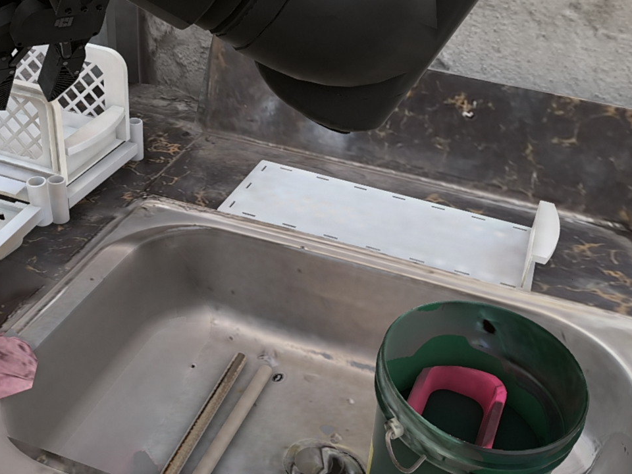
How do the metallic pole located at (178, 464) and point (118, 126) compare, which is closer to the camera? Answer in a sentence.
Checking the metallic pole located at (178, 464) against point (118, 126), the one with less depth is the metallic pole located at (178, 464).
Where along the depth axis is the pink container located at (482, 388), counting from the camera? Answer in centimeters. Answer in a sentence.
The pink container located at (482, 388) is at a depth of 70.6 centimetres.
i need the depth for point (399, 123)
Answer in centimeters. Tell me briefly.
Looking through the camera, point (399, 123) is about 100.4 centimetres away.
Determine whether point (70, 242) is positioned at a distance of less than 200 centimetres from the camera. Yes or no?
yes
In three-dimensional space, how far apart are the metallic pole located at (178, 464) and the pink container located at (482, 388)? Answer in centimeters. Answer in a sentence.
The distance separating the metallic pole located at (178, 464) and the pink container located at (482, 388) is roughly 30.8 centimetres.
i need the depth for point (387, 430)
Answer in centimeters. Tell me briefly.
The camera depth at point (387, 430) is 59.1 centimetres.
